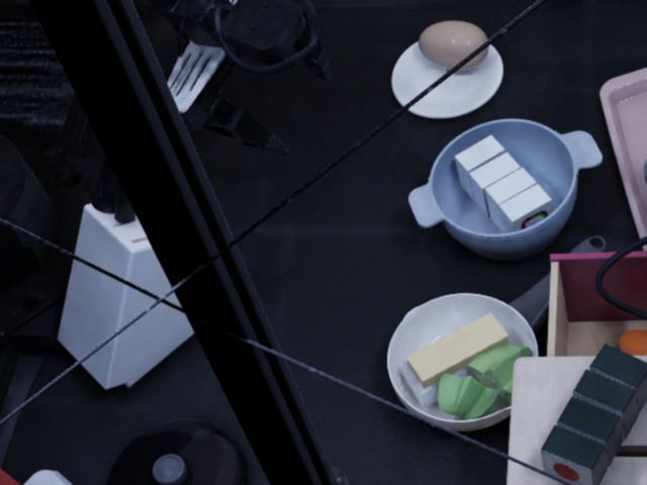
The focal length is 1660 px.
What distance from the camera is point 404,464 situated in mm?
1257

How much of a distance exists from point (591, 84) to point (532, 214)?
18.7cm

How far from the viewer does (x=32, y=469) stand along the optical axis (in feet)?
4.34

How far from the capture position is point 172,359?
1.36 metres

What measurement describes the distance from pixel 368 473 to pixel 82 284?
27.3cm

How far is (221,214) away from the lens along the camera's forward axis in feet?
1.86

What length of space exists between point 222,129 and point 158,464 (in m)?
0.27

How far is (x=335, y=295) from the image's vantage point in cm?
136.2

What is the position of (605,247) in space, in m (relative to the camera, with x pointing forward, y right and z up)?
(1.292, 0.219, -0.004)

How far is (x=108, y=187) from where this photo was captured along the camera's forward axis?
128.1 cm

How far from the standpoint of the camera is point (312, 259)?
4.554ft

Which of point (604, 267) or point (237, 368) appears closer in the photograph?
point (237, 368)

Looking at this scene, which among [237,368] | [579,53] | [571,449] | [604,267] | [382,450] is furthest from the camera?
[579,53]

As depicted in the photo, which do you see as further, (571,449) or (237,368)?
(571,449)

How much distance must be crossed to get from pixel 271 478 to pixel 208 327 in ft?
0.38

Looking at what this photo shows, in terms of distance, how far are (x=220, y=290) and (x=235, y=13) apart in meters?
0.69

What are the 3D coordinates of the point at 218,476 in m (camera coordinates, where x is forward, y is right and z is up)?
(1.269, -0.080, -0.179)

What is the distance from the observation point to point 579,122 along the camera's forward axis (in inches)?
55.67

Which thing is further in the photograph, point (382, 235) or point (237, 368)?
point (382, 235)

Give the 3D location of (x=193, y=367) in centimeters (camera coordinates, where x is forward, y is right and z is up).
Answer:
(134.9, -10.5, -10.1)

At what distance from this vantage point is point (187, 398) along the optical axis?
52.46 inches

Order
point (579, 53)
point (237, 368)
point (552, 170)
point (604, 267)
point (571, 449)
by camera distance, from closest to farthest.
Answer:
1. point (237, 368)
2. point (571, 449)
3. point (604, 267)
4. point (552, 170)
5. point (579, 53)

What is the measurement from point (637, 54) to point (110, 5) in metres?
1.02
